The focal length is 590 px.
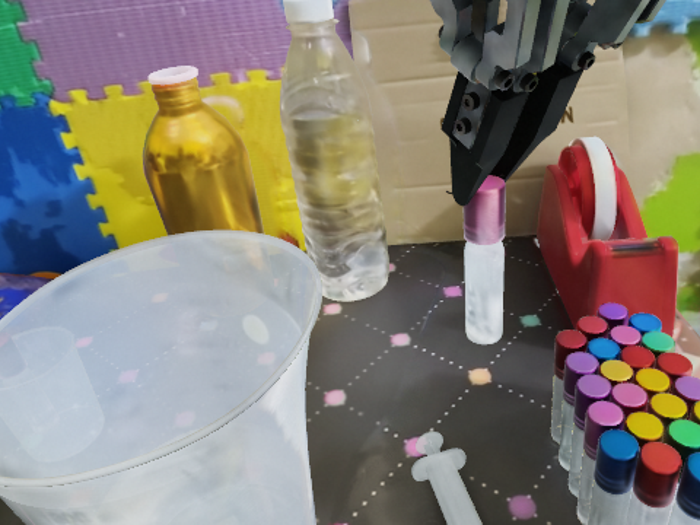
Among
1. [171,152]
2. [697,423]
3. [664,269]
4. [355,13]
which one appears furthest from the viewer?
[355,13]

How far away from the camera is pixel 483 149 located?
0.19 m

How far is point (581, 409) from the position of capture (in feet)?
0.91

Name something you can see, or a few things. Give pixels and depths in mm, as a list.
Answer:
- gold bottle [207,181]: 427 mm
- clear water bottle [356,264]: 464 mm
- clear plastic syringe [430,467]: 325 mm

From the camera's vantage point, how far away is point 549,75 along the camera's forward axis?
0.625ft

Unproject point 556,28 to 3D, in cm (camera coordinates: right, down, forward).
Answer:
(5.3, -6.1, 15.0)

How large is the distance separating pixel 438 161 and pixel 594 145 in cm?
13.9

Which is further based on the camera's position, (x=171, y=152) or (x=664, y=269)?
(x=171, y=152)

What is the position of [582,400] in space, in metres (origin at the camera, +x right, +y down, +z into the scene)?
(0.110, 0.065, 0.273)

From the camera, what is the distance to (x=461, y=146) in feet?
0.69

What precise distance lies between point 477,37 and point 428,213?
0.37 m

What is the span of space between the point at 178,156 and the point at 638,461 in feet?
1.11

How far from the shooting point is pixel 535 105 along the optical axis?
0.659 feet

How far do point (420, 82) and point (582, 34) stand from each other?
0.33 m

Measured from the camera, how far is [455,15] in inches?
6.36

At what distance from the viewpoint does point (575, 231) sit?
42.8 centimetres

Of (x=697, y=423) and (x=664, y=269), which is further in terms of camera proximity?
(x=664, y=269)

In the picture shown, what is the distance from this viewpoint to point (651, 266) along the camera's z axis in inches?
14.50
